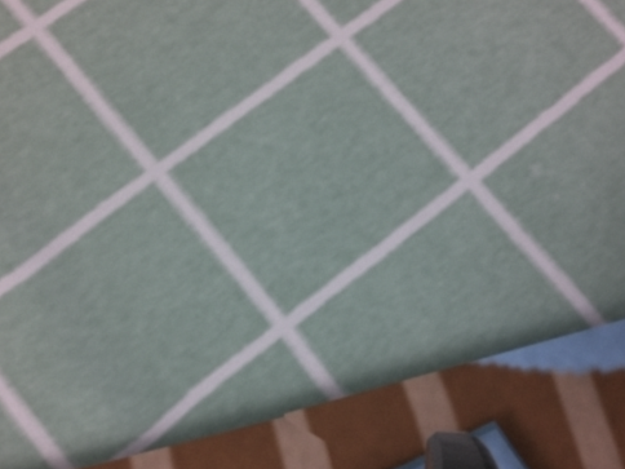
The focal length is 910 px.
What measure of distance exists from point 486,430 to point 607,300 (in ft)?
0.133

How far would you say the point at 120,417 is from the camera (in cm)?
16.3

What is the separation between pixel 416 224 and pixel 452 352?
1.01 inches

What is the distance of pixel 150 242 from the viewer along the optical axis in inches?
6.82

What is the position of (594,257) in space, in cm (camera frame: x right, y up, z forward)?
(5.5, -0.5, 18.0)

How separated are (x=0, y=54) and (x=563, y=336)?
0.121 m

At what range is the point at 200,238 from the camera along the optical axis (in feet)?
0.572

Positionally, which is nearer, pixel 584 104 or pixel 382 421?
pixel 382 421

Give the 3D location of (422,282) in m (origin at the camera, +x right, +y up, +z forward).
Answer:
(0.021, -0.009, 0.176)

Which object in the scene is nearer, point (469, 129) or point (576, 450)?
point (576, 450)

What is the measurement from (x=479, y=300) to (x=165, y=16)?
0.277 feet

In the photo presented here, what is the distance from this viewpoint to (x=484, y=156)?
0.603 feet

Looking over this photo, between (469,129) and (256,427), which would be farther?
(469,129)

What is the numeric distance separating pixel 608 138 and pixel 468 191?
32 millimetres

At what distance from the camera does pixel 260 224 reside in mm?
176

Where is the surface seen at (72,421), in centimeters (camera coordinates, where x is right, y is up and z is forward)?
(-4.3, -3.4, 16.3)

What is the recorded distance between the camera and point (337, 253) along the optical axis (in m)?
0.176

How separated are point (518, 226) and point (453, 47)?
1.56 inches

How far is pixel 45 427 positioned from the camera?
0.533 ft

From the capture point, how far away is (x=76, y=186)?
0.175 m

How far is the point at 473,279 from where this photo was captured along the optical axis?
0.581 ft
